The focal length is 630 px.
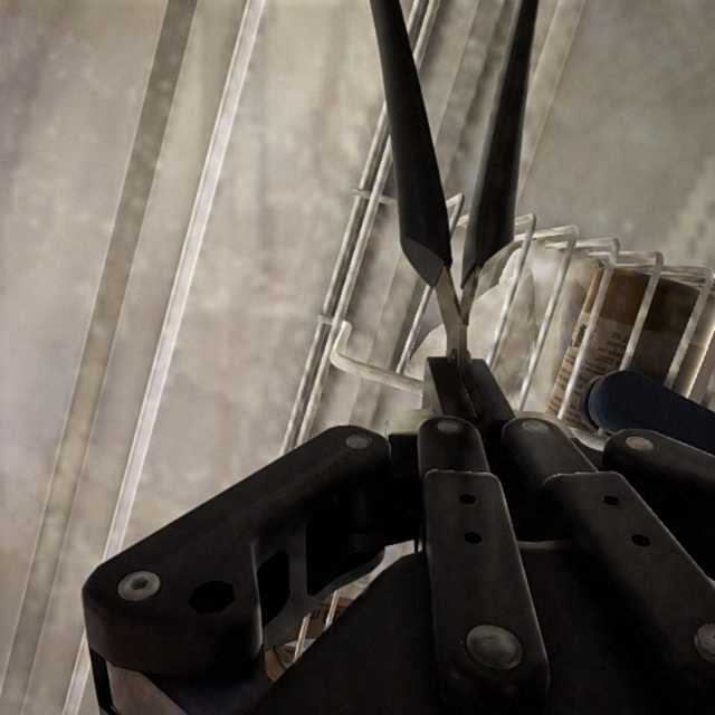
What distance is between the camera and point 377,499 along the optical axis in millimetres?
115

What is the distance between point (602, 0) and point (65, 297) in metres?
0.308

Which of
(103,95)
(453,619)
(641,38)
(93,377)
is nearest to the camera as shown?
(453,619)

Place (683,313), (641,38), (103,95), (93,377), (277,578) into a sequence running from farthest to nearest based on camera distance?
(93,377), (103,95), (641,38), (683,313), (277,578)

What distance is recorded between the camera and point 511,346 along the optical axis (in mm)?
282

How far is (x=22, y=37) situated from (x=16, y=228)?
0.315 ft

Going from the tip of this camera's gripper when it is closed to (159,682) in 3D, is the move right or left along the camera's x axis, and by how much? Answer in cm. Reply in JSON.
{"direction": "left", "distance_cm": 5.0}

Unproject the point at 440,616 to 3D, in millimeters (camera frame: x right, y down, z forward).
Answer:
(10, 30, 73)

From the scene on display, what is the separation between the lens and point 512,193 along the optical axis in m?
0.165

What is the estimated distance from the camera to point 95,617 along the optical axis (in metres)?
0.079

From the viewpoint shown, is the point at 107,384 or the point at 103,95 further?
the point at 107,384

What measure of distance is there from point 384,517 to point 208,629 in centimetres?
5.0

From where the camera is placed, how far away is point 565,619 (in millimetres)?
81

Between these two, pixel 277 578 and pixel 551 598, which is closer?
pixel 551 598

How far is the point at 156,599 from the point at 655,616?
0.061 meters

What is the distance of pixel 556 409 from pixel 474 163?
145 millimetres

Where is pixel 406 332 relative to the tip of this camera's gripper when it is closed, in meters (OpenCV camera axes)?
(0.000, -0.023, 0.163)

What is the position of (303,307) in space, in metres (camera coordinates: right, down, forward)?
(-0.028, -0.026, 0.325)

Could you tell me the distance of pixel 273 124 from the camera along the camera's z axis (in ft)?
1.032

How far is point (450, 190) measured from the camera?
321 mm

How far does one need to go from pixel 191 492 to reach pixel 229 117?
198 millimetres

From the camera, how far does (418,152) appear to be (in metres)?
0.165

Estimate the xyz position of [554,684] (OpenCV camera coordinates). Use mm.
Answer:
(22, 37, 71)

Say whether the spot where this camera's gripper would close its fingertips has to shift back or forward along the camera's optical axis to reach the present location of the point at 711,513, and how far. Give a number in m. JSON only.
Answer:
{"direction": "back", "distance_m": 0.055}

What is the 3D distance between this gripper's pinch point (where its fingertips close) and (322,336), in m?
0.159

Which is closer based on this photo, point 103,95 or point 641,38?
point 641,38

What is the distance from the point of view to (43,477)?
1.153 ft
